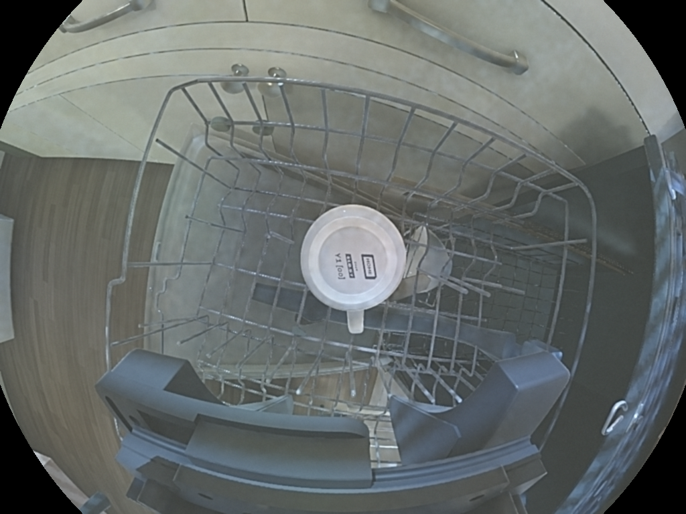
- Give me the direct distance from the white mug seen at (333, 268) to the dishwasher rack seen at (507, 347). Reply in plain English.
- The straight-line distance between the white mug seen at (333, 268) and the dishwasher rack seen at (507, 347) is 22.2 centimetres.
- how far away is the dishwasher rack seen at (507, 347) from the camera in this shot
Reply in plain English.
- The distance between the lens and the dishwasher rack seen at (507, 347) is 23.5 centimetres.
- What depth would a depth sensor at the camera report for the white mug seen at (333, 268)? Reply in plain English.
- From where the picture was taken, the white mug seen at (333, 268) is about 19.7 centimetres away.
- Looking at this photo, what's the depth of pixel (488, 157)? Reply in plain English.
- The distance between the lens and pixel (488, 157) is 33.1 centimetres.
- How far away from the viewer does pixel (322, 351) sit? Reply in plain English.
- Seen from the camera, pixel (322, 351) lies at a depth of 26.3 centimetres.
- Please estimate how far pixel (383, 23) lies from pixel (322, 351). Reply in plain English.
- The actual distance between pixel (383, 23) and pixel (322, 351) is close to 32.8 centimetres.
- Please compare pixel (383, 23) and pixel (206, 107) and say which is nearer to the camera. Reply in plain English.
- Looking at pixel (383, 23) and pixel (206, 107), the camera sits closer to pixel (383, 23).
